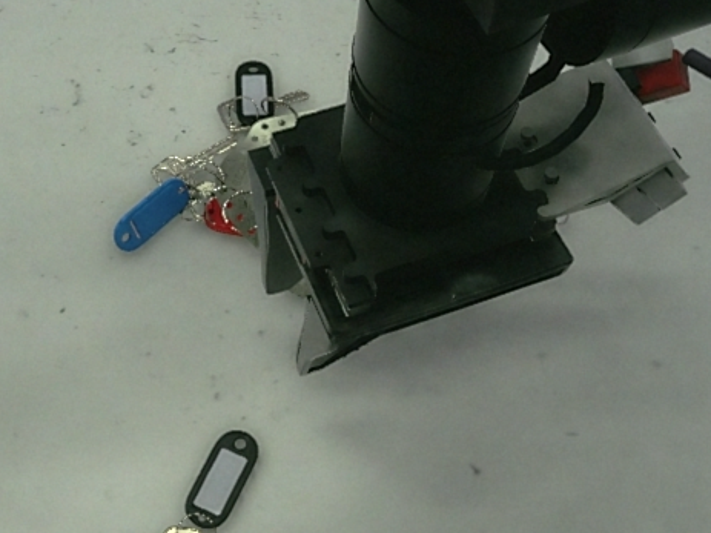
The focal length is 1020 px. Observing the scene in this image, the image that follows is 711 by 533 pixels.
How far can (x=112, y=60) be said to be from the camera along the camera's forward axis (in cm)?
59.0

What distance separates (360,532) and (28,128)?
290mm

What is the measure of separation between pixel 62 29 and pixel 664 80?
355mm

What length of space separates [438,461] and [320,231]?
15.7cm

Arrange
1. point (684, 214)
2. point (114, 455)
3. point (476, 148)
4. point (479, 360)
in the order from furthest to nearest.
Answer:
point (684, 214)
point (479, 360)
point (114, 455)
point (476, 148)

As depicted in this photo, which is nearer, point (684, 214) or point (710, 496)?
point (710, 496)

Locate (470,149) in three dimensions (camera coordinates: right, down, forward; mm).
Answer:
(37, -37, 333)

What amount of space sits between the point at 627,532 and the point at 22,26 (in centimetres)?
43.5

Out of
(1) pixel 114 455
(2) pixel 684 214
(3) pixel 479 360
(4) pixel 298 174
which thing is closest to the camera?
(4) pixel 298 174

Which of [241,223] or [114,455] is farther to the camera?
[241,223]

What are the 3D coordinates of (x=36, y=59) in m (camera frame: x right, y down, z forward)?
(-0.185, -0.120, 0.588)

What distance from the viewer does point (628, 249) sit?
541 mm

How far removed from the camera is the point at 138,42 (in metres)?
0.597

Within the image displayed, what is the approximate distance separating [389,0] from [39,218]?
0.309m

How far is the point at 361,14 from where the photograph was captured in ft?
1.014

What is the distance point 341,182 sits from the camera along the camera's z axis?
378 millimetres

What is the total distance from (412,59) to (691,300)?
288mm

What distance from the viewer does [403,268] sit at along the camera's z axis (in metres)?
0.366

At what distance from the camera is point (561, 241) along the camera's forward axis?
40.0cm

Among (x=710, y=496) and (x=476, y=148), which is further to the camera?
(x=710, y=496)

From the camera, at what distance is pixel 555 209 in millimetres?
384

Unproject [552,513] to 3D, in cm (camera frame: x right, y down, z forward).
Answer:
(9.0, 11.4, 46.9)

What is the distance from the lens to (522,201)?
0.382m
